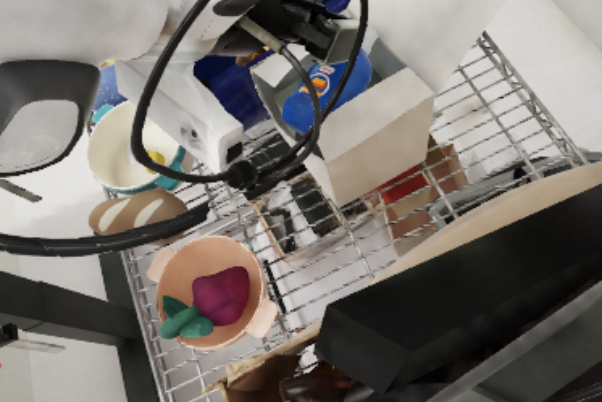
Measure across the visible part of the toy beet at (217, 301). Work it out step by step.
True size: about 9.2 cm
Endpoints: (166, 317), (250, 292)
Apparent size = sqrt((250 - 166)^2 + (317 - 292)^2) = 88 px
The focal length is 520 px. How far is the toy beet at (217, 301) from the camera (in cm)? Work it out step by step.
Distance = focal length * true size / apparent size = 520 * 9.2 / 88 = 54.4 cm
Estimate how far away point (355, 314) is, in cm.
29.1
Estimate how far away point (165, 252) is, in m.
0.580
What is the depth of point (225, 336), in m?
0.572
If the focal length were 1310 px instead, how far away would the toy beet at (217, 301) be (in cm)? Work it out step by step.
Distance = focal length * true size / apparent size = 1310 * 9.2 / 88 = 137.0 cm
